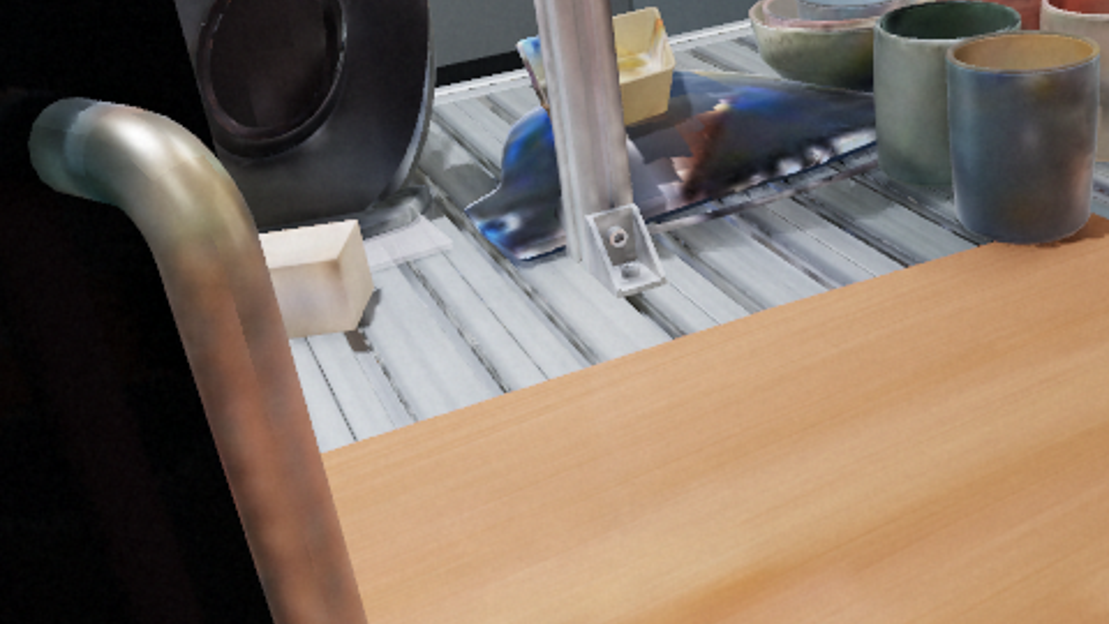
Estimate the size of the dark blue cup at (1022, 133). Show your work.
Physical size ~ 11.7 cm
Edge pixels: (1022, 30), (1022, 244)
Size in the image = 244 - 30 = 214 px
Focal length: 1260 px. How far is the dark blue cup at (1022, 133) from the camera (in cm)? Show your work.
Depth = focal length * physical size / size in the image = 1260 * 11.7 / 214 = 68.9 cm
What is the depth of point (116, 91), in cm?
18.4
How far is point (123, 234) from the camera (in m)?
0.190
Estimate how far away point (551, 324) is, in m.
0.654
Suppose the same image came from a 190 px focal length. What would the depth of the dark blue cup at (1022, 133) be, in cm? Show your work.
Depth = focal length * physical size / size in the image = 190 * 11.7 / 214 = 10.4 cm
